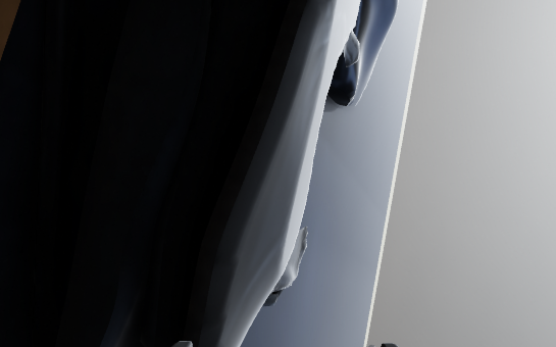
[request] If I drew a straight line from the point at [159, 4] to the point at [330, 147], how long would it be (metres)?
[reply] That's roughly 0.422 metres.
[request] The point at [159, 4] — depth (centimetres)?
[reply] 18.1 centimetres, roughly.
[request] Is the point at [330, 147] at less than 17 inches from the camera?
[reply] no
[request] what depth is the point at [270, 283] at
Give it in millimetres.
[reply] Roughly 220 millimetres.
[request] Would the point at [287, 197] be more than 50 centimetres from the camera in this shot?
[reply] no
